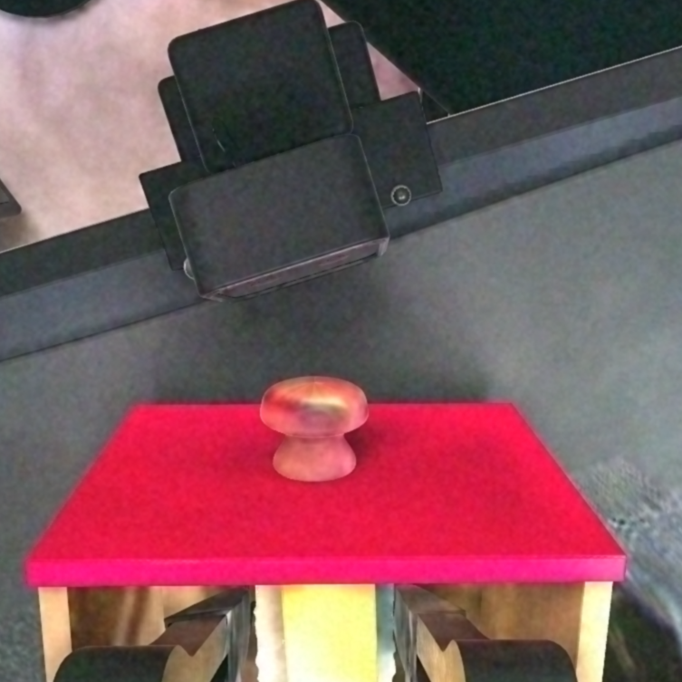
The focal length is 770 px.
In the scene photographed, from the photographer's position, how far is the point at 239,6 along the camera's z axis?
910mm

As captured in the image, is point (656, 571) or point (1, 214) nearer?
point (656, 571)

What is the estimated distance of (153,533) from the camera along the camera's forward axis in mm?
147

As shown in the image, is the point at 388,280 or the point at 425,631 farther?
the point at 388,280

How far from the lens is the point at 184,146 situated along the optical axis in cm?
21.8

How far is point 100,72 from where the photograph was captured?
924 mm

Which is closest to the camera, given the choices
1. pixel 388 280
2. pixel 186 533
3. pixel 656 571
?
pixel 186 533

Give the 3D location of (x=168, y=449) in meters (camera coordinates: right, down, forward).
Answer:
(-0.042, 0.027, 0.188)

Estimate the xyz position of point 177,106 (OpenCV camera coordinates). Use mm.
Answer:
(-46, -66, 215)

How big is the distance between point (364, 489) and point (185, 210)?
7.4cm

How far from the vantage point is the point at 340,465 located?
0.172 meters

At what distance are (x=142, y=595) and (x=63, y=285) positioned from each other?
9.3 cm

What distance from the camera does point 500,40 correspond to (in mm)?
412

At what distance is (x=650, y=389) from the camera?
9.29 inches

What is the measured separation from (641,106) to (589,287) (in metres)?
0.054

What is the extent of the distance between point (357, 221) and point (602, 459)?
0.402 feet

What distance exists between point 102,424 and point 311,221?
105 millimetres

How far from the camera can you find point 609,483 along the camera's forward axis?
9.59 inches

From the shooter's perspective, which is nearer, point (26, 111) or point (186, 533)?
point (186, 533)

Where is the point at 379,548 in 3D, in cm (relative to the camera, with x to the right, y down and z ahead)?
(0.7, 3.8, 14.2)

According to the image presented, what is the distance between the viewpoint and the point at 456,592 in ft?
0.766

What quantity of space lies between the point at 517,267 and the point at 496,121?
0.042m

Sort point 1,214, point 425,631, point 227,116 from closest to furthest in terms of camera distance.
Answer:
point 425,631 → point 227,116 → point 1,214
